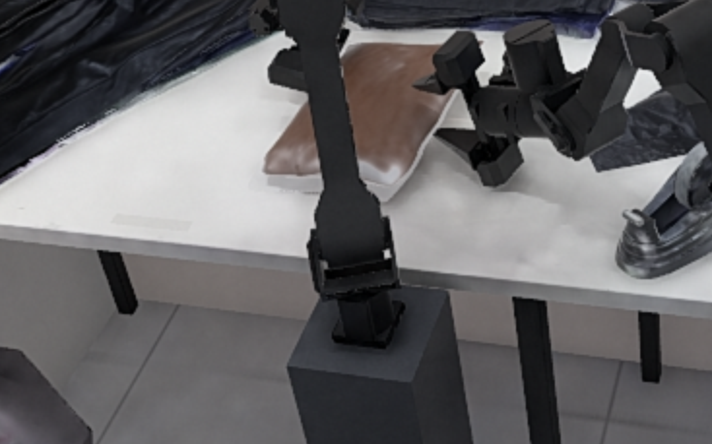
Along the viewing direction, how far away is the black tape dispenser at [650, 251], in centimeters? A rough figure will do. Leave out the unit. 159
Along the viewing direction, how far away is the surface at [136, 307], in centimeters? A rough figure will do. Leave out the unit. 307
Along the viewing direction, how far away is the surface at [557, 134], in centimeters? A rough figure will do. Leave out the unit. 158
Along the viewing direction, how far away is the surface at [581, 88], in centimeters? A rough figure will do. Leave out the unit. 154
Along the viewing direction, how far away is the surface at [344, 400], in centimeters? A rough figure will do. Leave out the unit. 161
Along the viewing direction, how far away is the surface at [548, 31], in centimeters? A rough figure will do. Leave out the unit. 160
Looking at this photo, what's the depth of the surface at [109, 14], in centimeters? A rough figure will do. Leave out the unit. 207
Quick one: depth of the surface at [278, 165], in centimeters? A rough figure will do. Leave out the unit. 181
